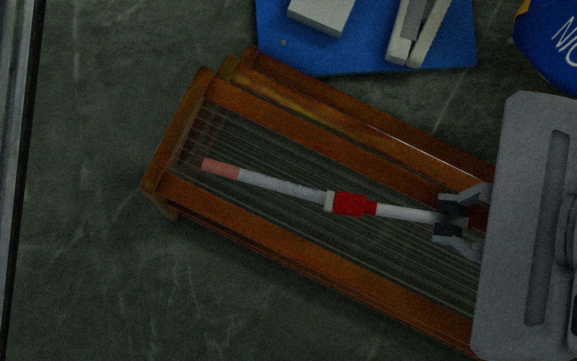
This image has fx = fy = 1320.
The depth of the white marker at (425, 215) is 3.3 ft.
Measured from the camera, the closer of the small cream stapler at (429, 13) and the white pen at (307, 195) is the white pen.
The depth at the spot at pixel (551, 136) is 3.1 ft.
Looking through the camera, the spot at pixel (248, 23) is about 4.5 ft away.
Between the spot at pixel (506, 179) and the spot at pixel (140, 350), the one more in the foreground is the spot at pixel (506, 179).
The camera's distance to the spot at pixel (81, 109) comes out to 4.4 ft.
